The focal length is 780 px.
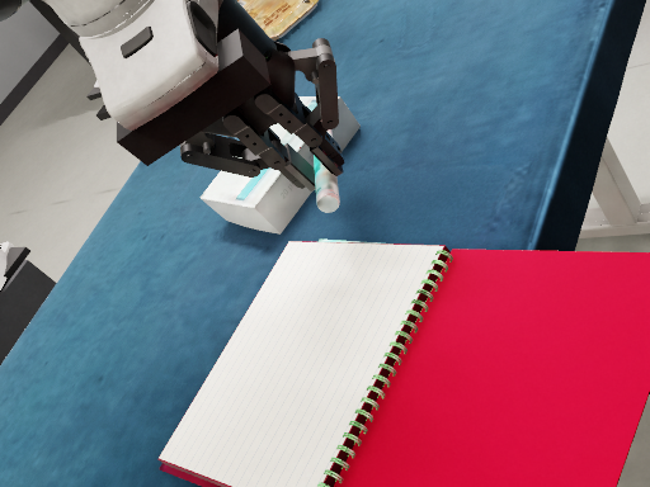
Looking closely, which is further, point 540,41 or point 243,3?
point 243,3

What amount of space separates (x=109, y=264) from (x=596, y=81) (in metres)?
0.535

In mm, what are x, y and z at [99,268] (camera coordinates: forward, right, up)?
(868, -251, -28)

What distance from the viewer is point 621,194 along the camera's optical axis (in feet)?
4.482

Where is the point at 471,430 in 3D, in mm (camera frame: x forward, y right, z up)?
(438, 82, -105)

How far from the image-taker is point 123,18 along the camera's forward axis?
0.419 m

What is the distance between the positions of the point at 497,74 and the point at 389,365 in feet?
0.978

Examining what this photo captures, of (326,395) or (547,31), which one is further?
(547,31)

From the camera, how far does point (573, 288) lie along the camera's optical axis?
460 millimetres

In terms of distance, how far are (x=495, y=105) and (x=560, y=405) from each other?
0.299m

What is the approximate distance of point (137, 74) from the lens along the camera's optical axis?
40.9 centimetres

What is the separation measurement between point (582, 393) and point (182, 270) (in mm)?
445

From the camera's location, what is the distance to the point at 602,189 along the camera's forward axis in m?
1.372

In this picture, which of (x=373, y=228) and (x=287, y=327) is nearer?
(x=287, y=327)

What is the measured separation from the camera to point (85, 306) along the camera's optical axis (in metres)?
0.827

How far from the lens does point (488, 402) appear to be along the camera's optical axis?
1.454 feet

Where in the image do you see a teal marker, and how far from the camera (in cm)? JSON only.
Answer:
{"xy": [323, 193], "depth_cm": 56.2}

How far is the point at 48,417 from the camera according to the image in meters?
0.722
